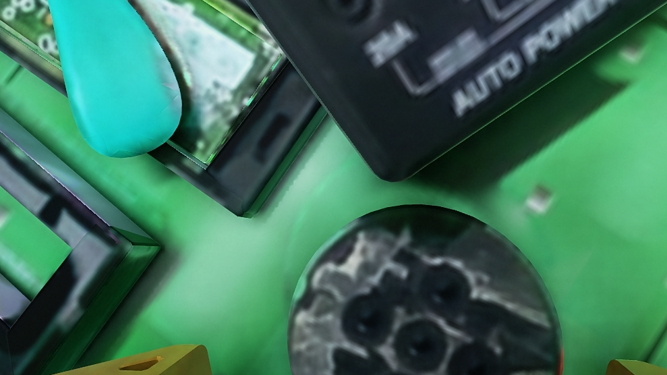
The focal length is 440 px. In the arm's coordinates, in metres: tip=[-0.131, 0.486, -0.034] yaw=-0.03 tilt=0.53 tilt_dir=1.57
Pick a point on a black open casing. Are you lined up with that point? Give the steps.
Black open casing: at (115, 248)
Where the gripper would land: (402, 350)
Offset right in the picture ~ -0.071 m
Offset up in the picture ~ 0.025 m
Picture right, in the arm's axes = (cos(yaw), sin(yaw)) = (cos(-0.03), sin(-0.03)) = (1.000, -0.030)
Picture up, in the arm's axes = (-sin(yaw), cos(yaw)) = (0.030, 1.000)
Move = offset right * picture right + offset up * picture up = -0.071 * (1.000, -0.030) + 0.025 * (0.030, 1.000) = (-0.070, 0.027) m
New position = tip + move = (-0.131, 0.486) + (-0.070, 0.027) = (-0.201, 0.513) m
Distance to move = sqrt((-0.070)**2 + 0.027**2) = 0.075 m
Lined up (within 0.02 m)? 0.075 >= 0.02, so no
